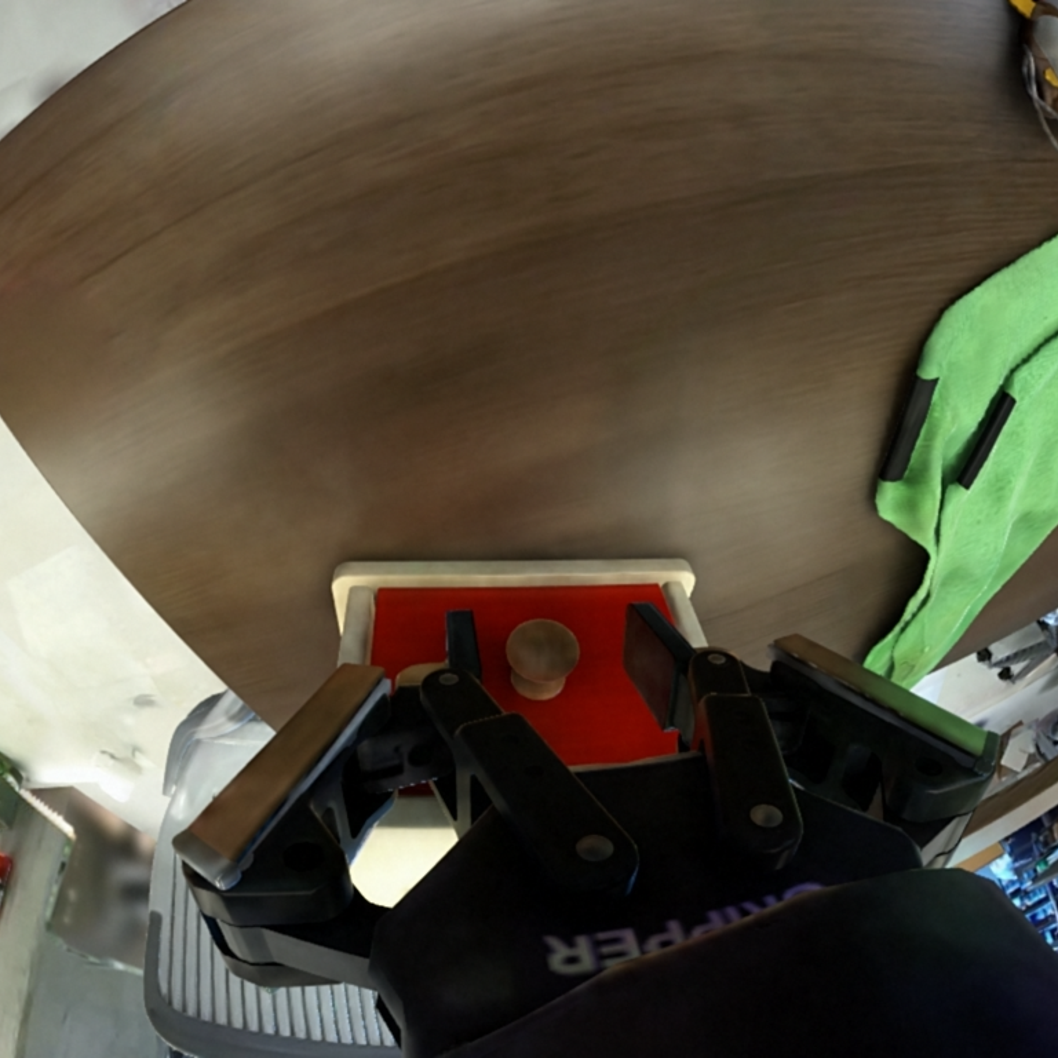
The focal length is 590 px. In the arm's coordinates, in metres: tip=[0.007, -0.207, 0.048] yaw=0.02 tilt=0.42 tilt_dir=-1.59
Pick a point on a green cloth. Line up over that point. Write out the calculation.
Green cloth: pixel (1021, 408)
Going straight down, the gripper lands at: (525, 509)
Offset right in the image ≈ 0.229 m
Offset up in the image ≈ 0.061 m
Image right, in the arm's axes = (cos(yaw), sin(yaw)) = (cos(0.02), sin(0.02)) = (1.000, 0.020)
Image up, in the arm's axes = (-sin(yaw), cos(yaw)) = (-0.020, 1.000)
Move = offset right * image right + offset up * image up = 0.229 * (1.000, 0.020) + 0.061 * (-0.020, 1.000) = (0.228, 0.066) m
Goal = tip + move = (0.007, -0.207) + (0.228, 0.066) = (0.235, -0.141) m
Length of the move = sqrt(0.228^2 + 0.066^2) = 0.237 m
Lined up before moving (within 0.02 m)? 0.237 >= 0.02, so no
